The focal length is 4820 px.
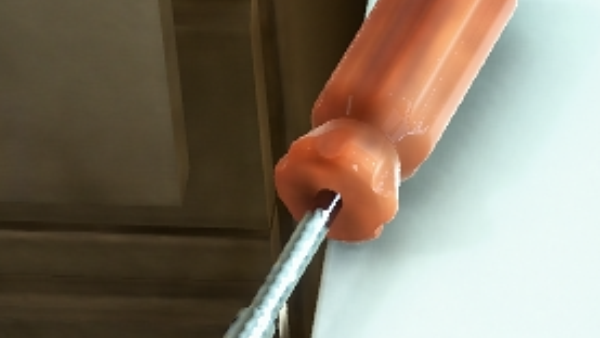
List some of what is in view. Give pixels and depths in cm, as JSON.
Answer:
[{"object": "screwdriver", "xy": [427, 5], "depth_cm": 114.9}]

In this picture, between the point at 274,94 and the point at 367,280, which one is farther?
the point at 274,94

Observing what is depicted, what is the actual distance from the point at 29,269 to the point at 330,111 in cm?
61.5

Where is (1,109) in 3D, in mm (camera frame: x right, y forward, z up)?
(-92, 1487, 18)

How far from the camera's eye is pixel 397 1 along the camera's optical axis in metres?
1.150

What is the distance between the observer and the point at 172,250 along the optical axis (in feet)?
5.641

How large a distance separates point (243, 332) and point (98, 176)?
42.2 cm

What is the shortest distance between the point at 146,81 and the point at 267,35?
0.203m

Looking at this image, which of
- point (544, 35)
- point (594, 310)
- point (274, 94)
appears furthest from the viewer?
point (274, 94)

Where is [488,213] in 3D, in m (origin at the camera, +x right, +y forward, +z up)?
(0.044, 1.137, -0.010)

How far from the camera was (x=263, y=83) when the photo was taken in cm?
167.9

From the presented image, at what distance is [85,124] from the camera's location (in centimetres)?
148.7

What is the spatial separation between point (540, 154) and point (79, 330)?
0.620 m

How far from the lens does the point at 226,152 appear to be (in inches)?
66.27

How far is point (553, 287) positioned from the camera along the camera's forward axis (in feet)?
3.664

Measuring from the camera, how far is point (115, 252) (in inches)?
67.84

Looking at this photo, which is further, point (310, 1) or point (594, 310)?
point (310, 1)

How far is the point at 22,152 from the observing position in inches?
58.97
